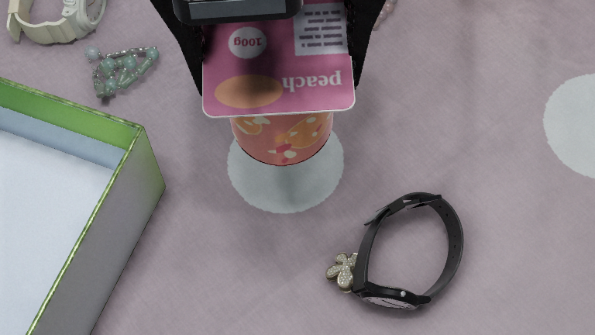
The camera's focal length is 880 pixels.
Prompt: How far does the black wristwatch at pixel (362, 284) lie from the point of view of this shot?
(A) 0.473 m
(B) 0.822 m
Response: (A)

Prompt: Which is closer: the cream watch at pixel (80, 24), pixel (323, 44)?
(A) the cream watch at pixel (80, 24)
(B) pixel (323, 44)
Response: (B)

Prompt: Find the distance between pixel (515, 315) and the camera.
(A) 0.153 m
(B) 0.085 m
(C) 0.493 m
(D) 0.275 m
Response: (C)

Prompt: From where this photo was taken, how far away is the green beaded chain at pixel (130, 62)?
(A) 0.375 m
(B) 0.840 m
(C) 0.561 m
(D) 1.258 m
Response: (C)

